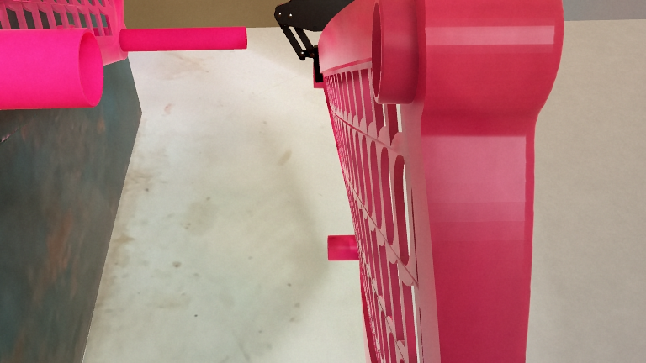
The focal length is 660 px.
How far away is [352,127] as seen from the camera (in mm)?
366

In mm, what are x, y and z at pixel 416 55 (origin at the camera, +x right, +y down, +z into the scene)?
(24, -33, 170)

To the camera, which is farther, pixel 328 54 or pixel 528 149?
pixel 328 54

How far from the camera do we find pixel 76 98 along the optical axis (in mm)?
209

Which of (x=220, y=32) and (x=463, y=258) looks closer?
(x=463, y=258)

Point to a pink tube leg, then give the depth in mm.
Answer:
[29,70], 203 mm

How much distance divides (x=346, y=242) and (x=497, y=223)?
0.583 meters

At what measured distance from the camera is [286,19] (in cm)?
60.2

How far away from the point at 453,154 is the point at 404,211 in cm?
7.3

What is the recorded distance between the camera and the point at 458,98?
0.169 metres

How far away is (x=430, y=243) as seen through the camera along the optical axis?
0.583 ft

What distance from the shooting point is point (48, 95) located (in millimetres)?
207

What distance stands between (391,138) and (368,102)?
0.061 meters

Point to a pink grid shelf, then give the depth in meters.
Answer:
(442, 71), 0.164 meters

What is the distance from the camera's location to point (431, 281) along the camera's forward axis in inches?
7.13

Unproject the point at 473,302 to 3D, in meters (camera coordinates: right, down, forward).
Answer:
(0.041, 0.033, 0.177)

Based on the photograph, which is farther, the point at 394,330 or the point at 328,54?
the point at 328,54

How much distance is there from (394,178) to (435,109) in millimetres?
74

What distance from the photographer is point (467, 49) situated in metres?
0.163
